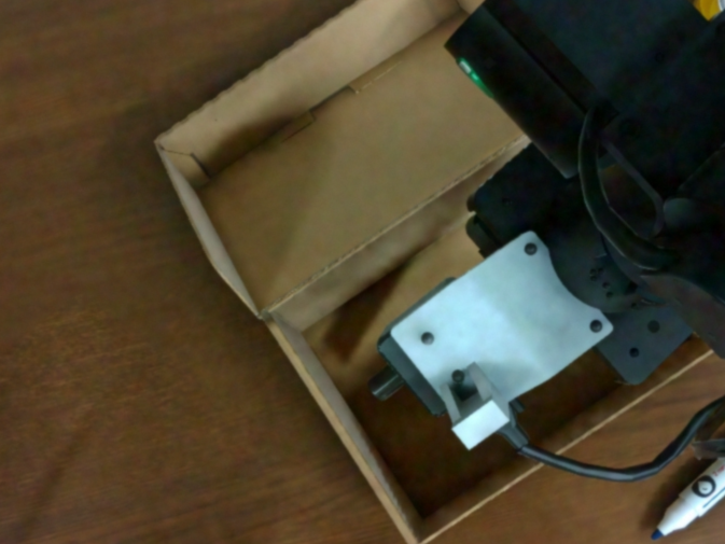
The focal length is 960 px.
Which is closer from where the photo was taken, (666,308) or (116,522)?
(666,308)

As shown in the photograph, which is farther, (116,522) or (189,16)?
(189,16)

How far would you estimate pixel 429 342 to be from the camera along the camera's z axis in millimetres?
375

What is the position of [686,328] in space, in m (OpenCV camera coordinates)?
(0.132, 0.023, 0.393)

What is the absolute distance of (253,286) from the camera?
48.6cm

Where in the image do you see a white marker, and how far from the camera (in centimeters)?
(703, 489), 51.7 centimeters

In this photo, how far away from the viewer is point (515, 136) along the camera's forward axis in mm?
473

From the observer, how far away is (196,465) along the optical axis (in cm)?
55.9

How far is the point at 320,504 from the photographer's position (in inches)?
21.63

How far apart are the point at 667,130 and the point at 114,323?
0.40m

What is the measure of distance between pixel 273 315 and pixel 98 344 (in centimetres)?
15.4

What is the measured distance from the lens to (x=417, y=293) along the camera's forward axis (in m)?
0.56

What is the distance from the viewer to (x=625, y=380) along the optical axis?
38.7 cm

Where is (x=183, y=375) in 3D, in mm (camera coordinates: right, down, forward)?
(-106, 61, 569)

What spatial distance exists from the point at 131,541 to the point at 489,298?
29.7 cm

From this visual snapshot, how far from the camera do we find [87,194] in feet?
1.94

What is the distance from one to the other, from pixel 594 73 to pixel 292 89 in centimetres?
31.4

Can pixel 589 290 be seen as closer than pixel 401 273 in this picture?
Yes
